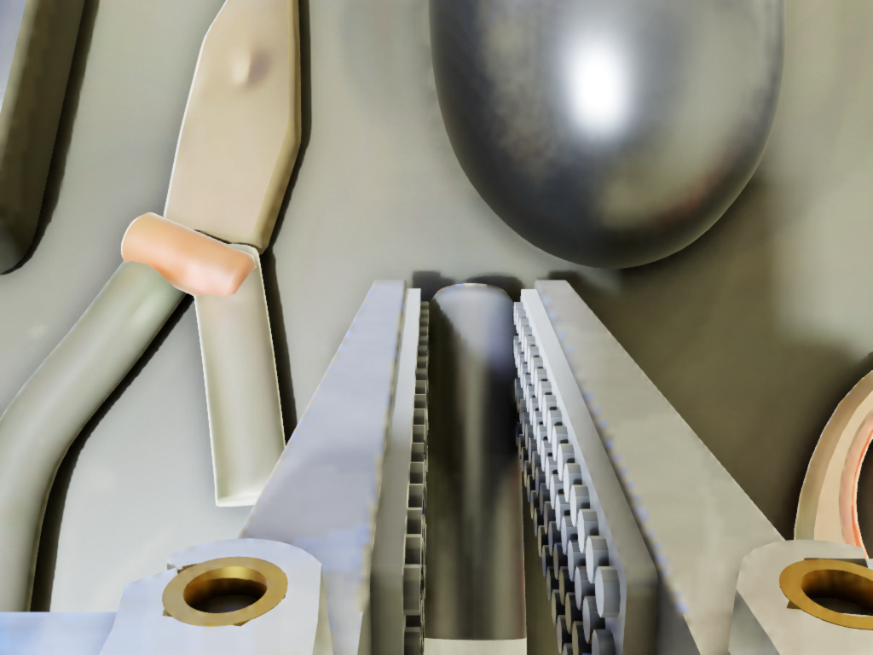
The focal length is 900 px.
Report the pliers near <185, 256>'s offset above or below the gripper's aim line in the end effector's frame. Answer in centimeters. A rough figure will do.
1 centimeter up
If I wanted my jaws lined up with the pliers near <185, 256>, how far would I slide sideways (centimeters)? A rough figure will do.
4 centimeters to the left
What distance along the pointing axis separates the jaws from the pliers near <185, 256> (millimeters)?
16 millimeters
